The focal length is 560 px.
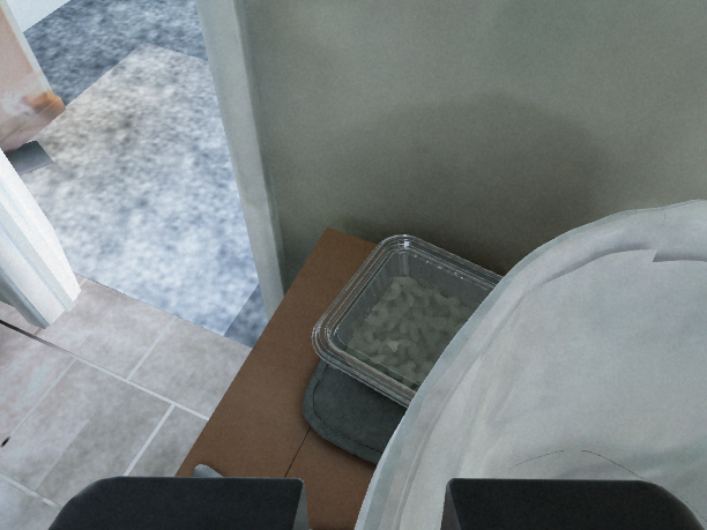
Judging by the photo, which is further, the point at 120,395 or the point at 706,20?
the point at 120,395

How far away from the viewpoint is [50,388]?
1.435m

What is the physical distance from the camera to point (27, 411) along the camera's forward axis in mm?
1399

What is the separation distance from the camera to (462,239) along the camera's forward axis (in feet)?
1.907

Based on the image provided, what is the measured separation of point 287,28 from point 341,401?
0.317 meters

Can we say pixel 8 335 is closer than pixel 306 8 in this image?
No

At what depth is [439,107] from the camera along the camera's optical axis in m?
0.471

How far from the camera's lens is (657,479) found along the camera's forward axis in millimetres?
259

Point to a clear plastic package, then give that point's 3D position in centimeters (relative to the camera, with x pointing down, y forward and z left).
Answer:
(409,245), at (-1.7, 50.1, -5.0)

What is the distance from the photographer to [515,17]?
0.389 meters

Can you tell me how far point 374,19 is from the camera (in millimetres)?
434

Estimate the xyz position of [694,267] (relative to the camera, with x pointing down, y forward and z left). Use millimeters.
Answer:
(1, 205, -125)

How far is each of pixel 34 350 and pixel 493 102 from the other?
1.469m

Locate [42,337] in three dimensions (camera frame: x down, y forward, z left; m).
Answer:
(0.196, 1.525, 0.838)

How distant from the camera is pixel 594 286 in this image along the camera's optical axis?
211 mm

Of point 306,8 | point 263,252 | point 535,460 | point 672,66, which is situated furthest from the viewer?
point 263,252

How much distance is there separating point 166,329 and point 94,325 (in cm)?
20.2

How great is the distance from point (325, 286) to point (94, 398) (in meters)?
1.103
